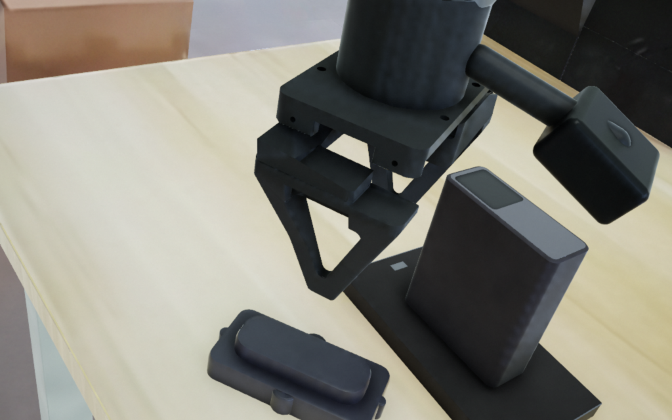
<question>Is point [452, 304] or is point [44, 50] the farther one from the camera?</question>
<answer>Point [44, 50]</answer>
<question>Estimate depth: the small black container at [294, 385]. (in meters)</question>
<answer>0.374 m</answer>
<question>If I'm looking through this camera, how far away is the dark grey power bank at [500, 304]? (in meters)</question>
<answer>0.376 m</answer>
<question>How far into the scene is point [457, 287], counting from the camera? (in meters)</question>
<answer>0.402 m</answer>
<question>How much distance separates the camera from point [281, 170]? (in meters)</question>
<answer>0.263 m</answer>
